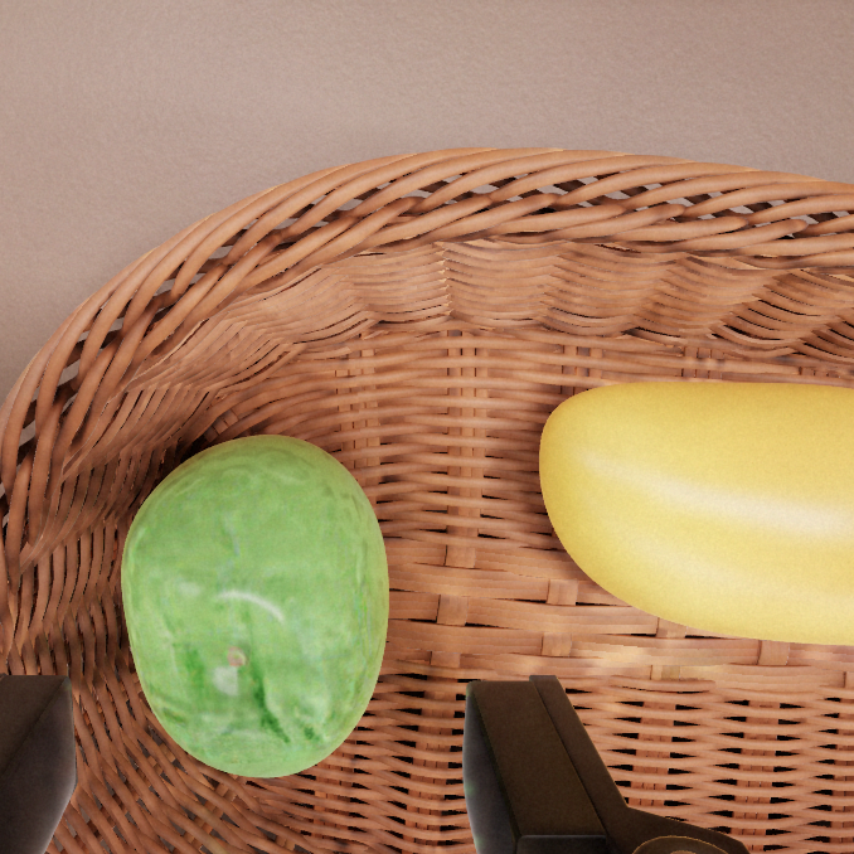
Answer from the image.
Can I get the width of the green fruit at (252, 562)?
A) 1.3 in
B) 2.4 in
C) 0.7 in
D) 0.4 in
B
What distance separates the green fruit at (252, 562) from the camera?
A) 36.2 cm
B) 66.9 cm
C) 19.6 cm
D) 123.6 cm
C
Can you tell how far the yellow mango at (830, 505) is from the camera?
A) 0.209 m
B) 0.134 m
A
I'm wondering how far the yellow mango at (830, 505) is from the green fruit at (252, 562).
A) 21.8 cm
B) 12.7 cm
B
